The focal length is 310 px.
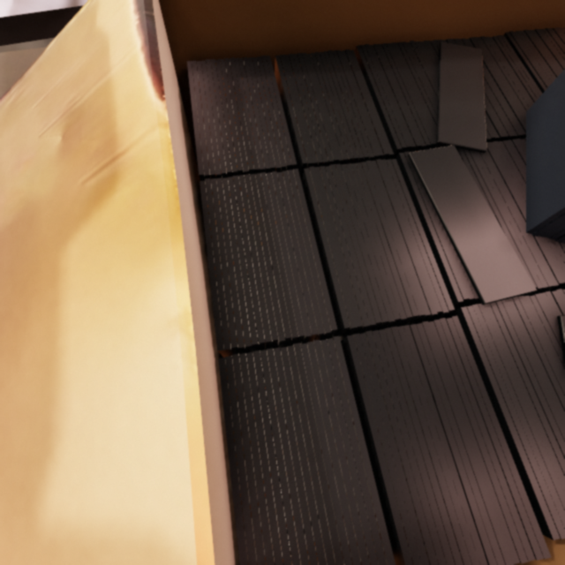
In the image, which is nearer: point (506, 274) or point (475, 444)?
point (475, 444)

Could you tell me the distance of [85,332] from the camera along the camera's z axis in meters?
0.108

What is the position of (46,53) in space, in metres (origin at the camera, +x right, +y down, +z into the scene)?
(-0.136, -0.132, 0.179)

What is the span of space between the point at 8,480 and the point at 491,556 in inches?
6.91

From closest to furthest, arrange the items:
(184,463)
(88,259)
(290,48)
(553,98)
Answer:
(184,463)
(88,259)
(553,98)
(290,48)

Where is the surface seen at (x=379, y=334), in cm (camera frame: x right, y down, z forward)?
(4.5, 2.4, 14.4)

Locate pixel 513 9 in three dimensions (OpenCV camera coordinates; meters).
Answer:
(0.167, -0.197, 0.224)

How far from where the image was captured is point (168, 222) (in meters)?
0.103

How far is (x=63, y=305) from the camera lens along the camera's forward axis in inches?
4.63

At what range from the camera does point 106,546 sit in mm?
84

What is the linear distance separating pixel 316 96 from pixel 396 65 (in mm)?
66

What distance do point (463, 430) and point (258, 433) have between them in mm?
87

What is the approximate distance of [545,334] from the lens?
0.486ft

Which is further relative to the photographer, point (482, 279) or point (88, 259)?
point (482, 279)

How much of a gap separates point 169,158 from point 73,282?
2.34 inches

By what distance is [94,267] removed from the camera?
0.376ft

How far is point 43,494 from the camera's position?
98 millimetres

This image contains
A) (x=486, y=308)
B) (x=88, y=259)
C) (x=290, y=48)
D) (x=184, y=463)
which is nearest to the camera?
(x=184, y=463)

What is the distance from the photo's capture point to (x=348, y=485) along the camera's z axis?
122 mm

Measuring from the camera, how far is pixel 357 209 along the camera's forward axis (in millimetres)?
169

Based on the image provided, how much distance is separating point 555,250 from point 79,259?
229 millimetres

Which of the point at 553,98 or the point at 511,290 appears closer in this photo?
the point at 511,290

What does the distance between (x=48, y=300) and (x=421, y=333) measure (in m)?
0.160
